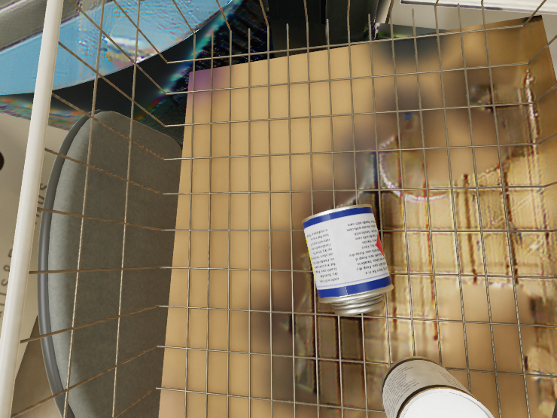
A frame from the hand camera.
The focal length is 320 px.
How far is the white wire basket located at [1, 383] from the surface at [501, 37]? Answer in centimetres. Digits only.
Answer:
52
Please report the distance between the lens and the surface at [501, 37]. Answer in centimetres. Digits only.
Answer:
34
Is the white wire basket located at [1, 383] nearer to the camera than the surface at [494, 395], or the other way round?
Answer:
white wire basket located at [1, 383]
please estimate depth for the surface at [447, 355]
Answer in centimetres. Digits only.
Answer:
31
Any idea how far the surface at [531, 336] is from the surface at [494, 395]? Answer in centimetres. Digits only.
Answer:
6
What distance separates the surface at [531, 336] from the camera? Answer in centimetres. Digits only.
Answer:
30
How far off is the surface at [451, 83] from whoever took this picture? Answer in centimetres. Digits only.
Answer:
35
